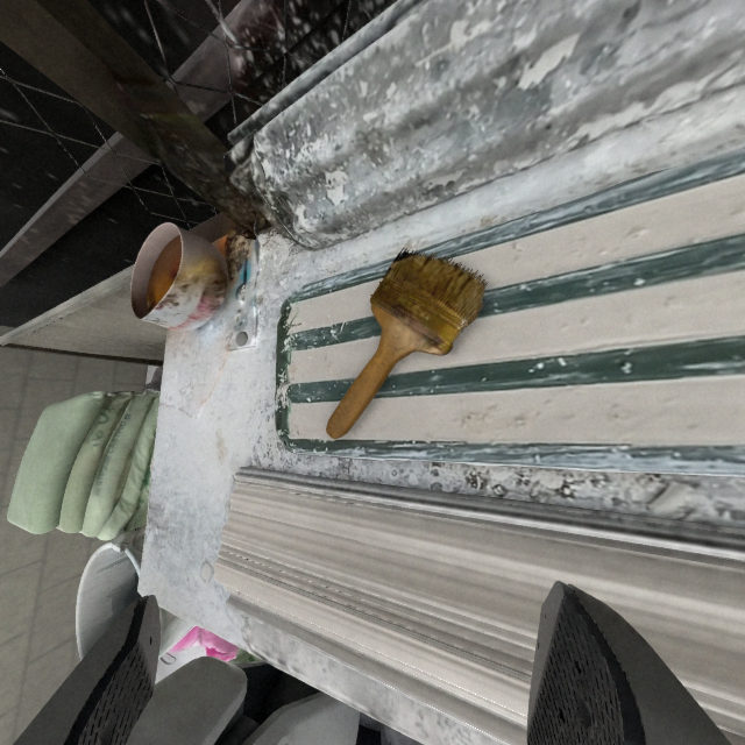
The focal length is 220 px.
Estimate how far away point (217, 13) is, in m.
0.23
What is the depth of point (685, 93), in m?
0.18
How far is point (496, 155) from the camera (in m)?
0.22
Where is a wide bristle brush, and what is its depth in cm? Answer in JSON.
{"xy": [427, 293], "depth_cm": 21.0}
